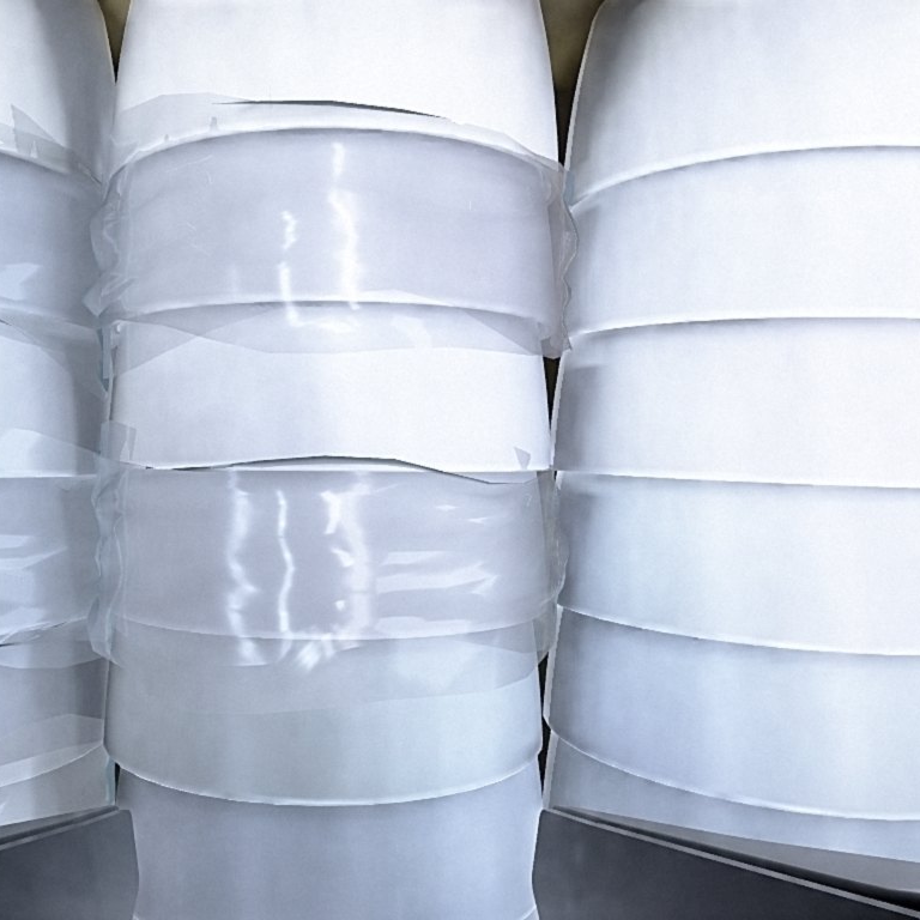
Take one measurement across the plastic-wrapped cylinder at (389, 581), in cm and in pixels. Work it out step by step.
True size ≈ 10.8 cm
Endpoints: (100, 563), (559, 593)
Apparent size = √((559 - 100)² + (593 - 563)²) = 460 px
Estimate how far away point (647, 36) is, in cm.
21.9
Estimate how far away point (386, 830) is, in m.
0.201
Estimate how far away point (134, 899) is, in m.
0.102
